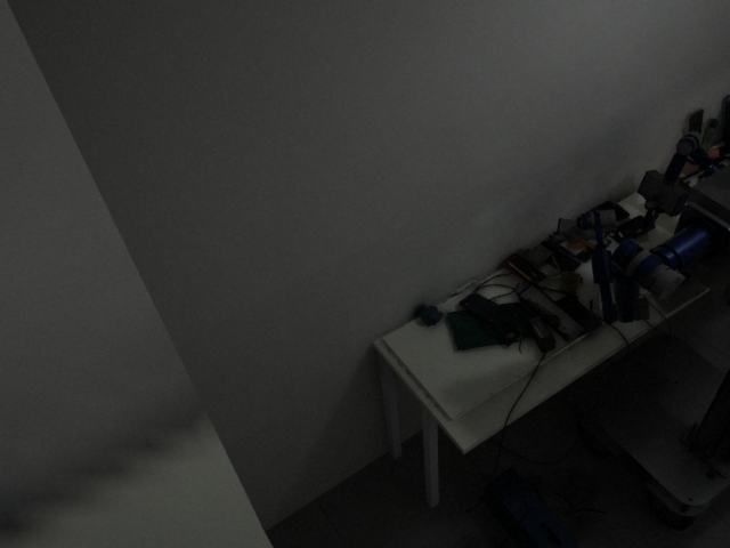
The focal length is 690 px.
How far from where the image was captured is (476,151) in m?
1.997

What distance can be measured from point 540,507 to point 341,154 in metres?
1.511

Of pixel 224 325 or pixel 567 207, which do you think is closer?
pixel 224 325

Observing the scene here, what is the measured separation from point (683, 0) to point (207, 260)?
163.7 centimetres

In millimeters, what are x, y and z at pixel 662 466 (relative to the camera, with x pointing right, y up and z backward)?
(997, -645, -2329)

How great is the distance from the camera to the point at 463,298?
2359 millimetres

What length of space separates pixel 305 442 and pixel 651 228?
1.454 m

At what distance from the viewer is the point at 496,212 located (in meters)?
2.246

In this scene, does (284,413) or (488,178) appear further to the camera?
(284,413)

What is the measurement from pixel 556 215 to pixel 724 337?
121.3cm

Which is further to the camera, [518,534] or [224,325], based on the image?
[518,534]

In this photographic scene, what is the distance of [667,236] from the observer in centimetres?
246.8

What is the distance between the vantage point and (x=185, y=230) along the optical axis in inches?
62.22

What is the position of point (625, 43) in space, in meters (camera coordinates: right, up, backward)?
(0.784, 0.691, -2.087)

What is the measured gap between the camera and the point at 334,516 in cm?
268.7

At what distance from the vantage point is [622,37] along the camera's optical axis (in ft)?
6.751

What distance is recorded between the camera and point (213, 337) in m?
1.850
